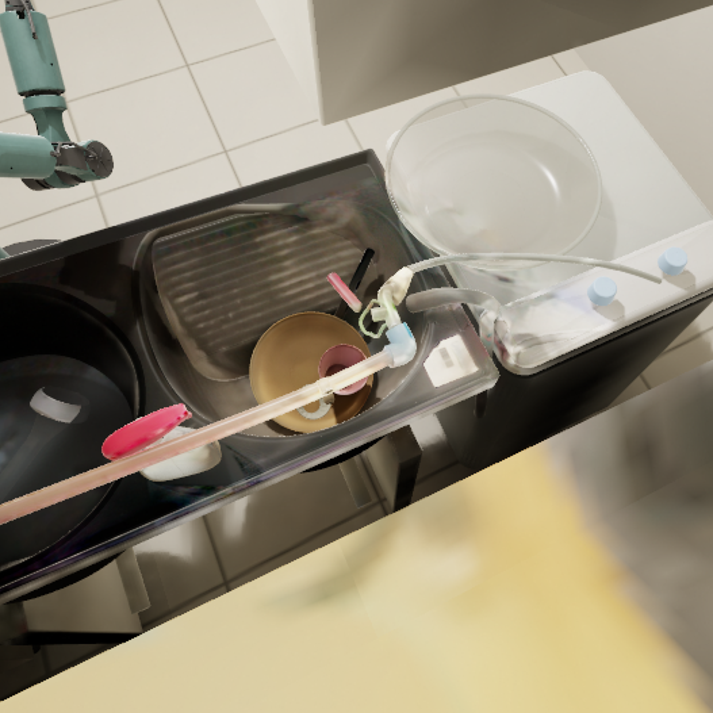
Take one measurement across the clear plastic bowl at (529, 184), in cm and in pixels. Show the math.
True size ≈ 42.1 cm
Opposite edges: (385, 174), (600, 174)
Size in pixels = 600 − 385 = 215 px
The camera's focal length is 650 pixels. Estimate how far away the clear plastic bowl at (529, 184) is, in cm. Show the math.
Distance = focal length × true size / size in pixels = 650 × 42.1 / 215 = 127.3 cm
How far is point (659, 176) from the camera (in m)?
1.382
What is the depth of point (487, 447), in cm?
167.1
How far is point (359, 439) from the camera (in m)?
1.057
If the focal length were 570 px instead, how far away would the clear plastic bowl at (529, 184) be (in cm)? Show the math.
Distance = focal length × true size / size in pixels = 570 × 42.1 / 215 = 111.6 cm
